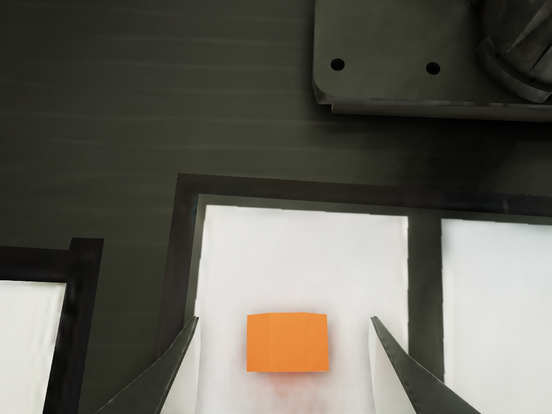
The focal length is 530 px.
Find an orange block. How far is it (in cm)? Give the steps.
Position in the image: (268, 341)
Endpoints: (246, 342), (327, 341)
Size in the image = √((327 − 246)² + (342 − 341)²) = 81 px
True size ≈ 2.9 cm
Depth = focal length × true size ÷ size in the image = 530 × 2.9 ÷ 81 = 19.0 cm
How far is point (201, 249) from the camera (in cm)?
22.1
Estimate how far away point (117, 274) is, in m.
0.218
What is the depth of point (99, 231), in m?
0.224
